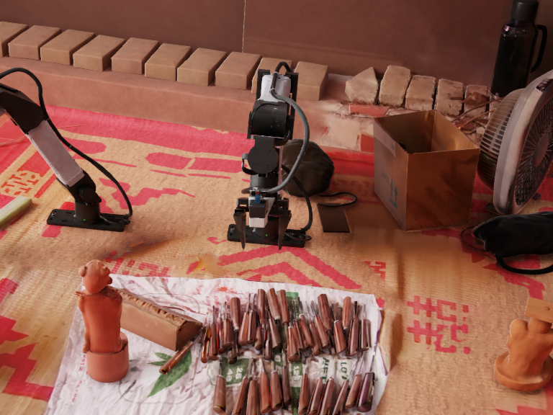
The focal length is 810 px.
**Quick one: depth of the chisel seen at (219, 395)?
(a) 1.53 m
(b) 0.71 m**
(a) 1.53 m

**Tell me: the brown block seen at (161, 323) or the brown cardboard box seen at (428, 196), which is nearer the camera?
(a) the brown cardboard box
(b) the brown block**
(b) the brown block

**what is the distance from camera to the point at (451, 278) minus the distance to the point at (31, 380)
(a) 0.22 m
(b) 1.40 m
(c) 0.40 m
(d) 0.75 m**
(c) 0.40 m

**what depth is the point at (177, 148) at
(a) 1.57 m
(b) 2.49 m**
(b) 2.49 m

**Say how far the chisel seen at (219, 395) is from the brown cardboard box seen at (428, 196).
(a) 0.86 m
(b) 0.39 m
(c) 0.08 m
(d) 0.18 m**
(a) 0.86 m

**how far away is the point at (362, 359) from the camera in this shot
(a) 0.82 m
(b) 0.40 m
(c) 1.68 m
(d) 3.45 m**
(c) 1.68 m

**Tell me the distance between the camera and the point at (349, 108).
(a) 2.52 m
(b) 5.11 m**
(a) 2.52 m

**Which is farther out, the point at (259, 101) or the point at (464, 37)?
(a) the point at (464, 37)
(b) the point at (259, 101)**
(a) the point at (464, 37)

